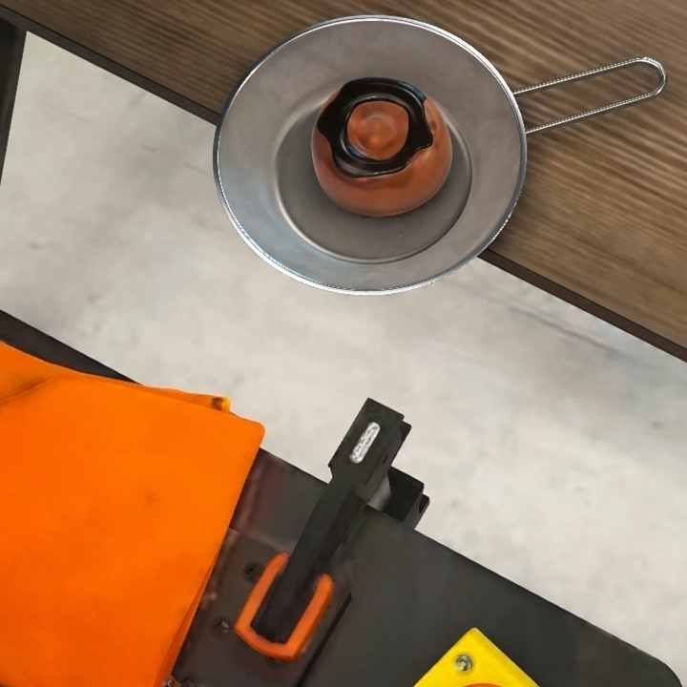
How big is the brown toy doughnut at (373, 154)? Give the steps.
Actual span ≈ 6.2 cm
Edge pixels: (369, 76), (392, 214)
Apparent span = √((392 - 369)² + (214 - 76)²) = 140 px
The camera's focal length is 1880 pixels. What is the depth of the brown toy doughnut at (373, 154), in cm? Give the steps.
Depth = focal length · actual span / apparent span = 1880 · 6.2 / 140 = 83.3 cm
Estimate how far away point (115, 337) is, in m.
1.548
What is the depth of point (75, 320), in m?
1.551
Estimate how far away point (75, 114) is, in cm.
161.9
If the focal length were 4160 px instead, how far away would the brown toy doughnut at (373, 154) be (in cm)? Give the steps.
Depth = focal length · actual span / apparent span = 4160 · 6.2 / 140 = 184.2 cm
